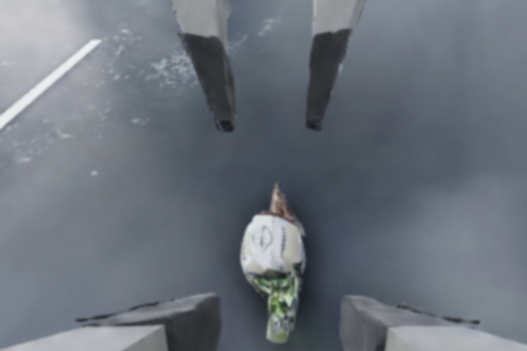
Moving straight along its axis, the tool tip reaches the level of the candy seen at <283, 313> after 2.4 cm.
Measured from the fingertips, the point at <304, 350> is 3.3 cm away.
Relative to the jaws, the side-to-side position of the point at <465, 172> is 8.0 cm to the right.
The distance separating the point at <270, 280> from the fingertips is 4.0 cm.
